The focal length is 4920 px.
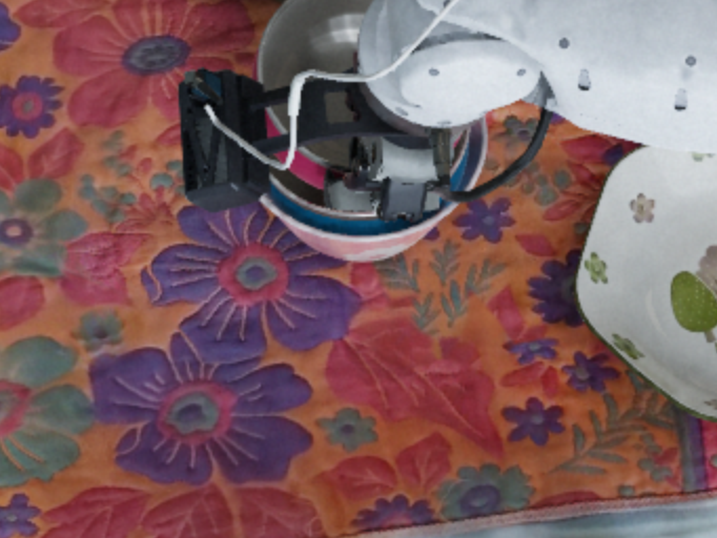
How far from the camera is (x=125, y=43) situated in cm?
285.1

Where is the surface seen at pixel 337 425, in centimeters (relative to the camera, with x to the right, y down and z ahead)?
(-1.2, 8.6, 270.8)

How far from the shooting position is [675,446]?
2704 millimetres

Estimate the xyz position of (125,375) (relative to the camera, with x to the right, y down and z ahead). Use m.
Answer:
(-0.129, 0.059, 2.725)

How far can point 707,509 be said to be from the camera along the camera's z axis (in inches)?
105.69

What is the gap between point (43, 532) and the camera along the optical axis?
105.09 inches

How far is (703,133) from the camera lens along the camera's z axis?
2.381m

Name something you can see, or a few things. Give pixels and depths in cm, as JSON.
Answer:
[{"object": "pink bowl", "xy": [360, 246], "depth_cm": 271.7}]

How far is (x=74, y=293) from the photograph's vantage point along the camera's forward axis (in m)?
2.756

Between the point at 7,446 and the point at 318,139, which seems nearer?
the point at 318,139

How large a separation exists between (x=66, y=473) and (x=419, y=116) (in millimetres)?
340

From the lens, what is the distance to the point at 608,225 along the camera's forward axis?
275.0 cm

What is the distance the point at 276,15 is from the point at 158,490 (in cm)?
26.7

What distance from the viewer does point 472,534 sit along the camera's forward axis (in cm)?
267.3

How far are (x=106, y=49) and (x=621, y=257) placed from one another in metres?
0.331

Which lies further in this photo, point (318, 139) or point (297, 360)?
point (297, 360)

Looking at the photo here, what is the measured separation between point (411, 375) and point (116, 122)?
23.7 centimetres
